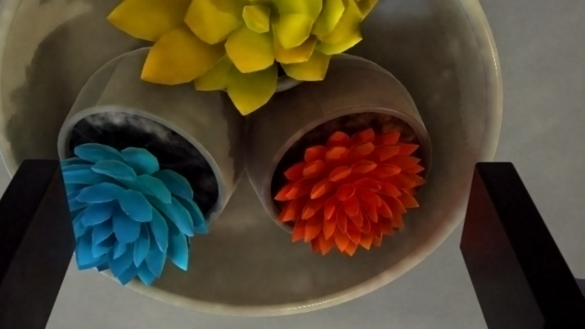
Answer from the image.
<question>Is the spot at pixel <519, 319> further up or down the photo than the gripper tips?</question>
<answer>The spot at pixel <519, 319> is further down in the photo.</answer>
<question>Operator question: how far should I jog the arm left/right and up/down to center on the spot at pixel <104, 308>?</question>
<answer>8.4 cm to the left and 17.4 cm down to line up with the spot at pixel <104, 308>.</answer>
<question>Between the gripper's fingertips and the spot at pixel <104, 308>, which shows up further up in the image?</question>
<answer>The gripper's fingertips are further up in the image.</answer>
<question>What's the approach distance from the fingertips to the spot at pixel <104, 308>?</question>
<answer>Around 12.2 cm forward.</answer>
